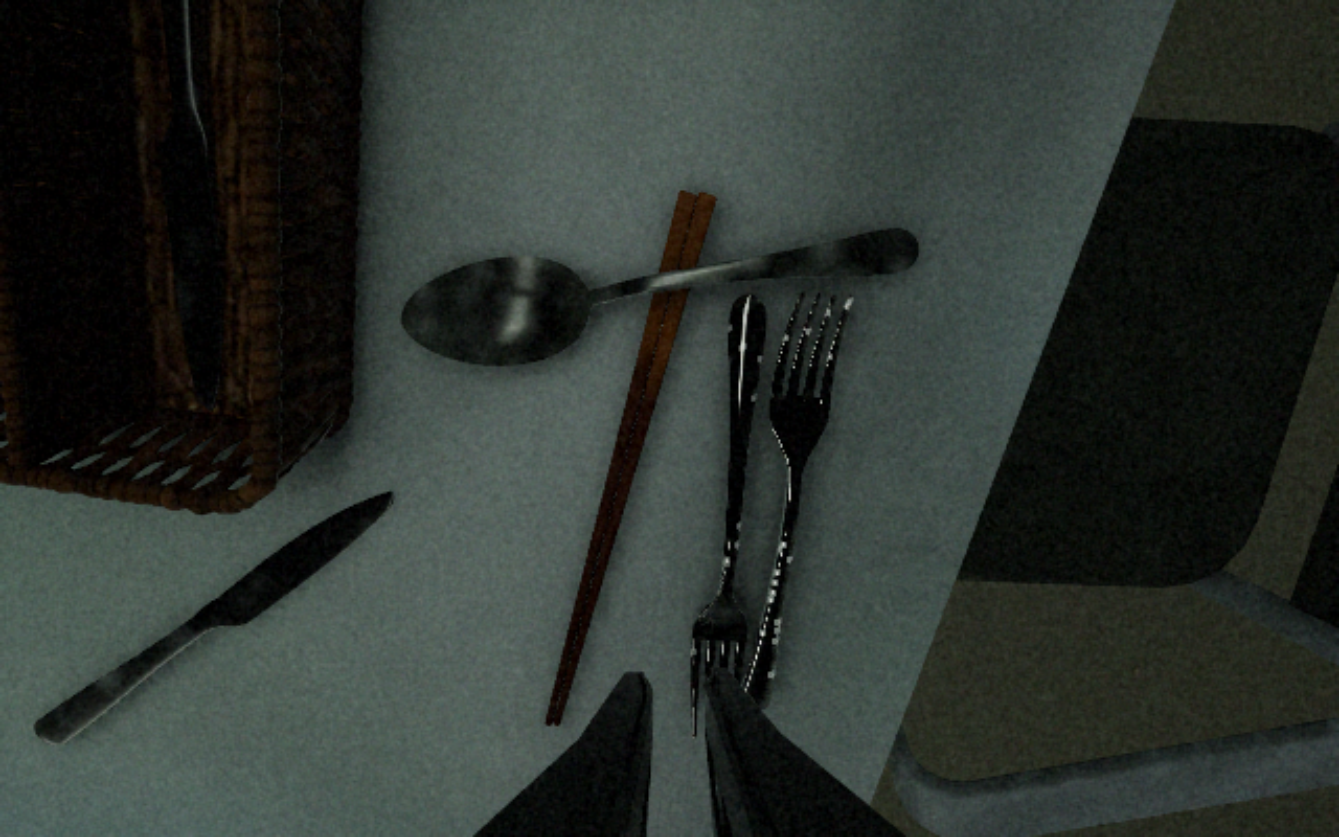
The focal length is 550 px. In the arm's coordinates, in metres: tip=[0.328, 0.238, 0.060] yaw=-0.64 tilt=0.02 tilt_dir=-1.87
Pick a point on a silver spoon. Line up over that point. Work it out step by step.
Silver spoon: at (519, 308)
Where the gripper would land: (673, 499)
Gap right in the image ≈ -0.060 m
Gap up in the image ≈ 0.081 m
Image right, in the arm's axes = (cos(yaw), sin(yaw)) = (cos(-0.64), sin(-0.64)) = (0.802, -0.597)
Image up, in the arm's axes = (-sin(yaw), cos(yaw)) = (0.597, 0.802)
Move = gap right × image right + gap up × image up = -0.060 × (0.802, -0.597) + 0.081 × (0.597, 0.802) = (0.000, 0.101) m
Goal = tip + move = (0.328, 0.238) + (0.000, 0.101) = (0.328, 0.339) m
Length of the move = √(0.000² + 0.101²) = 0.101 m
Lined up before moving (within 0.02 m)? 0.101 ≥ 0.02, so no
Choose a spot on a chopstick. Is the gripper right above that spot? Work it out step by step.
Chopstick: at (637, 381)
Where the gripper would land: (673, 499)
Gap right in the image ≈ -0.015 m
Gap up in the image ≈ 0.052 m
Image right, in the arm's axes = (cos(yaw), sin(yaw)) = (cos(-0.64), sin(-0.64)) = (0.802, -0.597)
Image up, in the arm's axes = (-sin(yaw), cos(yaw)) = (0.597, 0.802)
Move = gap right × image right + gap up × image up = -0.015 × (0.802, -0.597) + 0.052 × (0.597, 0.802) = (0.019, 0.051) m
Goal = tip + move = (0.328, 0.238) + (0.019, 0.051) = (0.347, 0.289) m
Length of the move = √(0.019² + 0.051²) = 0.054 m
Lined up (within 0.02 m)? 0.054 ≥ 0.02, so no
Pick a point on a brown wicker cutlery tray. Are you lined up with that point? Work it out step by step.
Brown wicker cutlery tray: at (289, 306)
Where the gripper would land: (673, 499)
Gap right in the image ≈ -0.127 m
Gap up in the image ≈ 0.083 m
Image right, in the arm's axes = (cos(yaw), sin(yaw)) = (cos(-0.64), sin(-0.64)) = (0.802, -0.597)
Image up, in the arm's axes = (-sin(yaw), cos(yaw)) = (0.597, 0.802)
Move = gap right × image right + gap up × image up = -0.127 × (0.802, -0.597) + 0.083 × (0.597, 0.802) = (-0.052, 0.142) m
Goal = tip + move = (0.328, 0.238) + (-0.052, 0.142) = (0.276, 0.380) m
Length of the move = √((-0.052)² + 0.142²) = 0.151 m
Lined up (within 0.02 m)? 0.151 ≥ 0.02, so no
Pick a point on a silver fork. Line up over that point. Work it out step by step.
Silver fork: at (747, 354)
Where the gripper would land: (673, 499)
Gap right in the image ≈ 0.029 m
Gap up in the image ≈ 0.063 m
Image right, in the arm's axes = (cos(yaw), sin(yaw)) = (cos(-0.64), sin(-0.64)) = (0.802, -0.597)
Image up, in the arm's axes = (-sin(yaw), cos(yaw)) = (0.597, 0.802)
Move = gap right × image right + gap up × image up = 0.029 × (0.802, -0.597) + 0.063 × (0.597, 0.802) = (0.061, 0.033) m
Goal = tip + move = (0.328, 0.238) + (0.061, 0.033) = (0.389, 0.271) m
Length of the move = √(0.061² + 0.033²) = 0.069 m
Lined up before moving (within 0.02 m)? 0.069 ≥ 0.02, so no
